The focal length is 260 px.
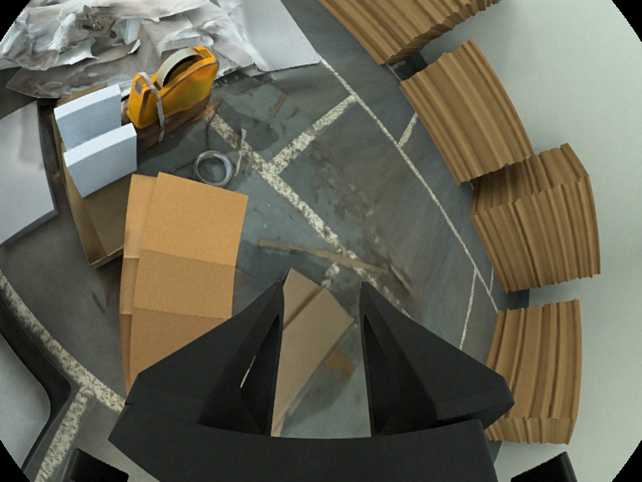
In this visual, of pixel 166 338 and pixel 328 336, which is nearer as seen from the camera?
pixel 166 338

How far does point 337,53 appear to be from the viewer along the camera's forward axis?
100.9cm

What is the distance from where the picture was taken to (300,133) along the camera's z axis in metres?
0.74

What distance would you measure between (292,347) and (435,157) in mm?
1268

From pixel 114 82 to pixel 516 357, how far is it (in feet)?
6.90

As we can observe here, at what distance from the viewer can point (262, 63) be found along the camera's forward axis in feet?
2.30

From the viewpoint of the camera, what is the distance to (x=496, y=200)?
1.35 metres

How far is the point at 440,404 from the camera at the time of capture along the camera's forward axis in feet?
0.12

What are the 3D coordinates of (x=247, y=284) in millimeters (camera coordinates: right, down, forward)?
(-160, 94, 550)

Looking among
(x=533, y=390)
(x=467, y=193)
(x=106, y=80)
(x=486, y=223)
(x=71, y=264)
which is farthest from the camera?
(x=467, y=193)

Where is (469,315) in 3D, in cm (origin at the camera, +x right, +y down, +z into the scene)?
(78.1, 39.4, 117.8)

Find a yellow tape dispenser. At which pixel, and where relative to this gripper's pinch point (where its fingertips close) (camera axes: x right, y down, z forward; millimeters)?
(193, 75), offset (-251, -348, 283)

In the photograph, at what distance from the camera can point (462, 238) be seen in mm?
1296

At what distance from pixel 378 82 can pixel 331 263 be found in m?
1.03

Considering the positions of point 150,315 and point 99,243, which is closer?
point 150,315

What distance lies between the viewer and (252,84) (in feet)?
2.22

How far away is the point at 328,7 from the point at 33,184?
1.65m

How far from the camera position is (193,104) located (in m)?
0.49
